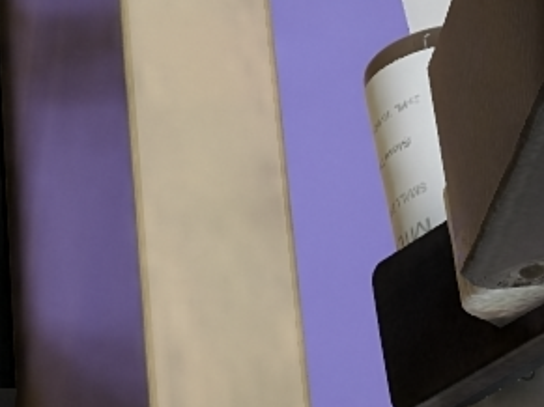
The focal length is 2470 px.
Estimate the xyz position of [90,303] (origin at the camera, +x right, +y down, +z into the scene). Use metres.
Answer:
(-0.013, 0.007, 0.182)

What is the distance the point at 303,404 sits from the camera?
0.149 m

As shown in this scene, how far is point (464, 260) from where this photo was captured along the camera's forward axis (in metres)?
0.267

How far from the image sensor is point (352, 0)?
516 mm

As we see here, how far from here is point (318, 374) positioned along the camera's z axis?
1.546 feet

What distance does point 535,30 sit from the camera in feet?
0.760

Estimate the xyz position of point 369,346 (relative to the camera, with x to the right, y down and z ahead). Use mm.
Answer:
(19, 28, 480)

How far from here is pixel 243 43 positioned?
6.28 inches

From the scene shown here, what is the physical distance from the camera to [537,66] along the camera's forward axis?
23.2 centimetres

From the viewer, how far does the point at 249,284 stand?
152 mm

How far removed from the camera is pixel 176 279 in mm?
152
